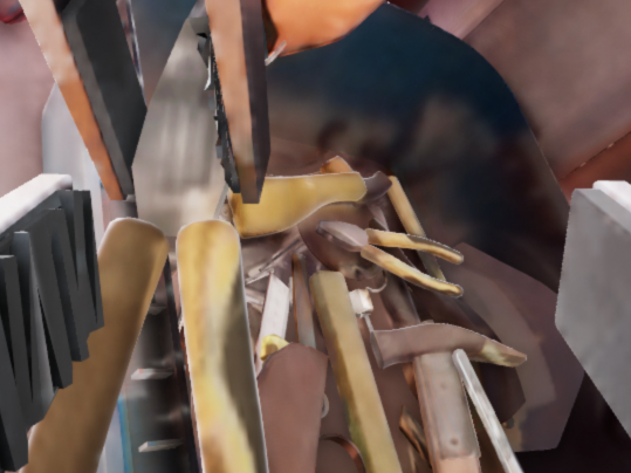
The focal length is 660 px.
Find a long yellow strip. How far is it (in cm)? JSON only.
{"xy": [375, 441], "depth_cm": 43.1}
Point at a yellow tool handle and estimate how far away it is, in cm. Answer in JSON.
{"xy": [294, 206], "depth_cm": 48.8}
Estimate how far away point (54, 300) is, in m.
0.071
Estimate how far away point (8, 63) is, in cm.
46.0
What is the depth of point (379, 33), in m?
0.541
